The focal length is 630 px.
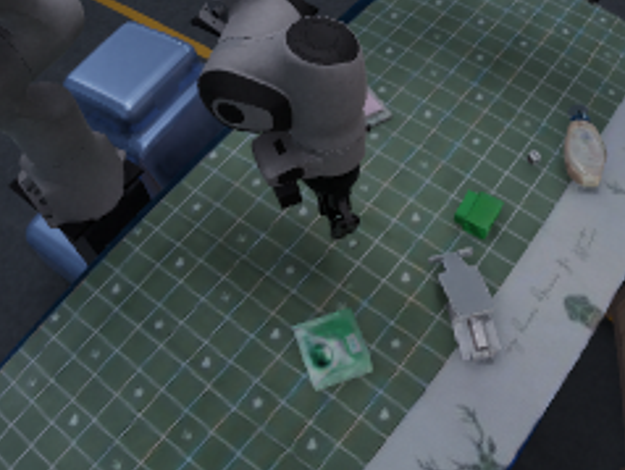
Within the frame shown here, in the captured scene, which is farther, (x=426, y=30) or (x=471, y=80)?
(x=426, y=30)

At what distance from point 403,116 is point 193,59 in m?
0.424

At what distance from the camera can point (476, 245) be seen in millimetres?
951

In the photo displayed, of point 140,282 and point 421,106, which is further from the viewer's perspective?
point 421,106

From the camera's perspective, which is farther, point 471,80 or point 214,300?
point 471,80

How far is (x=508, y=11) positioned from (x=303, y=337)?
819mm

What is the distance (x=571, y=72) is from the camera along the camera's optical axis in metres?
1.133

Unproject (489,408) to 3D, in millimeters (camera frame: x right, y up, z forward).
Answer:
(246, -233, 822)

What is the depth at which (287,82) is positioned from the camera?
61.1 cm

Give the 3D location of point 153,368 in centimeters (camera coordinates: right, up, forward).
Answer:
(-23.0, -19.2, 87.8)

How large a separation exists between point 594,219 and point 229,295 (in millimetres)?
598

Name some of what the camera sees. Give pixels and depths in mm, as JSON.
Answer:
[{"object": "white bottle", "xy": [589, 145], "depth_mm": 987}, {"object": "green toy block", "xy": [471, 213], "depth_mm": 946}, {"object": "green packet", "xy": [334, 353], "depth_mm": 870}]

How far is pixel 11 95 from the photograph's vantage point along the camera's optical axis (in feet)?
2.455

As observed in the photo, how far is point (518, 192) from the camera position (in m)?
0.996

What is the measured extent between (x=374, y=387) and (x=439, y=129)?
1.539 ft

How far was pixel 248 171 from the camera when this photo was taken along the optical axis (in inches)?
41.17

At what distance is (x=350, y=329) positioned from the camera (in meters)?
0.890

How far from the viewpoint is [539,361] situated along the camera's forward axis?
2.794 ft
